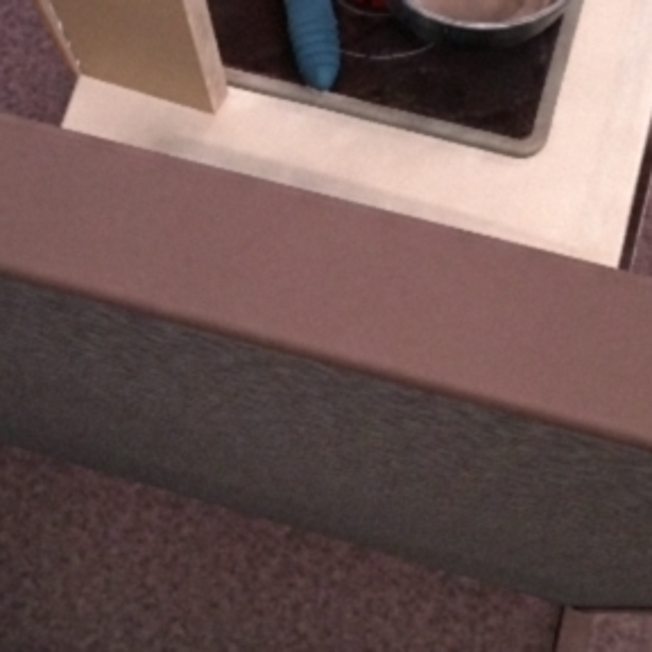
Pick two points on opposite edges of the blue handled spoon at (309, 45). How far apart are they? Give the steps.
True span ≈ 2.3 cm
Edge pixels: (292, 47), (339, 43)
Span in the image = √((339 - 292)² + (47 - 43)²) = 47 px
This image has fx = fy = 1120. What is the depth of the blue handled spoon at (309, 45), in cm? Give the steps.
Depth = focal length · true span / span in the image = 1120 · 2.3 / 47 = 54.8 cm
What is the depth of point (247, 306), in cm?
29.2
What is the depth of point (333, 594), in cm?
112.4
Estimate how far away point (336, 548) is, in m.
1.13
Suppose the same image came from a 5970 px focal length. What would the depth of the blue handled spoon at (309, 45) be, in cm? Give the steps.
Depth = focal length · true span / span in the image = 5970 · 2.3 / 47 = 292.1 cm
